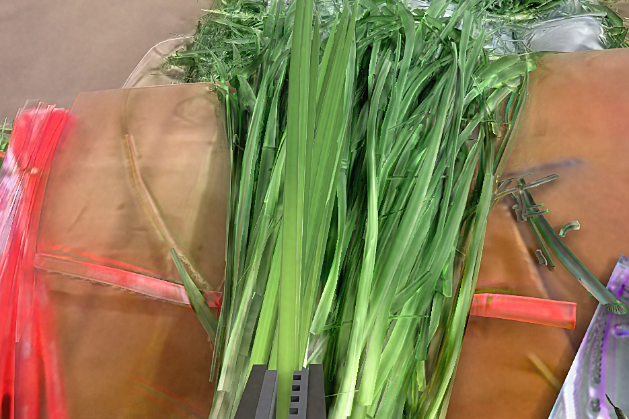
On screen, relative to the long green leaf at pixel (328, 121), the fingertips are lower.
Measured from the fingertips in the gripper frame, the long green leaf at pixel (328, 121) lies 1.3 centimetres right, 6.8 centimetres up and 18.5 centimetres forward.
